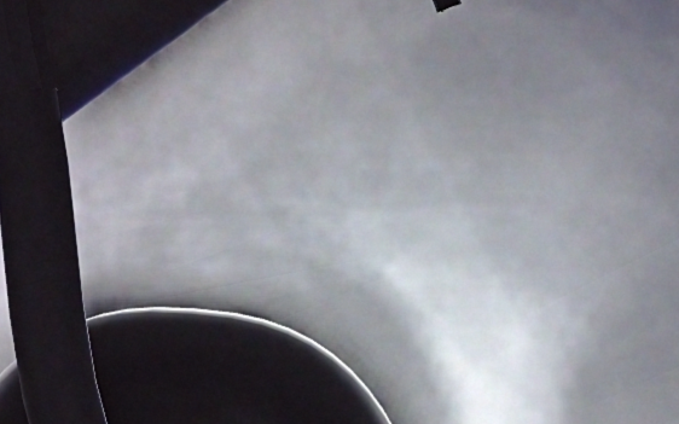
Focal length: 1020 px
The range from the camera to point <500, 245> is 0.118 metres.
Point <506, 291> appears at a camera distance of 0.119 metres.
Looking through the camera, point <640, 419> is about 0.121 metres away.
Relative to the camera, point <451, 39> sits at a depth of 0.113 metres.
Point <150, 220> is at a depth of 0.119 metres.
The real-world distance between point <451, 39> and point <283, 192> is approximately 0.026 metres.
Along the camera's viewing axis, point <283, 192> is 0.118 metres out.
